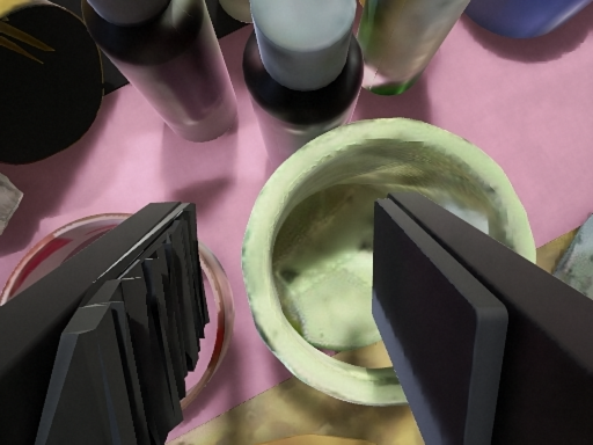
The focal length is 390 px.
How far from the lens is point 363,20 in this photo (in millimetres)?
142

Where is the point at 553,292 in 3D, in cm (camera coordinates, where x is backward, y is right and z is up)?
(-3.8, 2.5, -0.7)

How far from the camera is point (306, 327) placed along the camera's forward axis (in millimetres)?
159

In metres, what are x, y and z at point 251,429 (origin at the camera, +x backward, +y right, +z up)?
(-0.161, -0.018, -0.085)

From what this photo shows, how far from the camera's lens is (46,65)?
0.555 feet

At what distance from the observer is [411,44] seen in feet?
0.43

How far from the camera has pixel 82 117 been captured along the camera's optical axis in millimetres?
171

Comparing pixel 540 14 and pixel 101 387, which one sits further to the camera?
pixel 540 14

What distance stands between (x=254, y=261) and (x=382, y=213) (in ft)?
0.12

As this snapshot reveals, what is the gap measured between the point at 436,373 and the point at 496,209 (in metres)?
0.07

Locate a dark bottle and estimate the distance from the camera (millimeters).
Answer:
[147, 44], 99 millimeters

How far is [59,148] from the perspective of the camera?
0.16 metres

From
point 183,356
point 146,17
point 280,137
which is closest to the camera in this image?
point 183,356

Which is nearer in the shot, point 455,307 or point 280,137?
point 455,307

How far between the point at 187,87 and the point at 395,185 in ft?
0.26

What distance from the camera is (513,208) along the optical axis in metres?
0.10

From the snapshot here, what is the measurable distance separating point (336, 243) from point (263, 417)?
78 millimetres

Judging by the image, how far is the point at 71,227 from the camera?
147 mm
